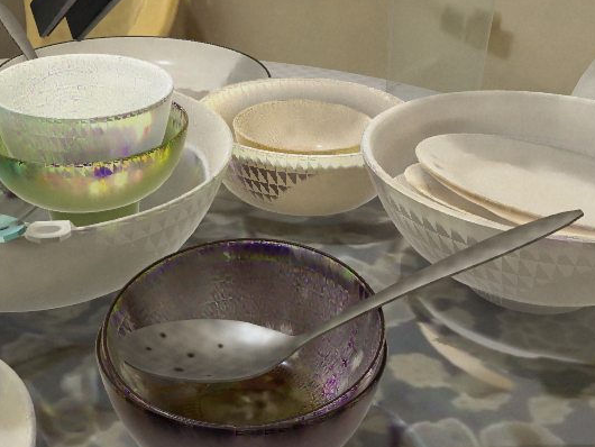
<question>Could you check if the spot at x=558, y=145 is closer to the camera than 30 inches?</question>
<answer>Yep.</answer>
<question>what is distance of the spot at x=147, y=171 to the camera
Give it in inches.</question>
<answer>20.7 inches.</answer>
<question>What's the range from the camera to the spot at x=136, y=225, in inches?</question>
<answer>18.2 inches.</answer>
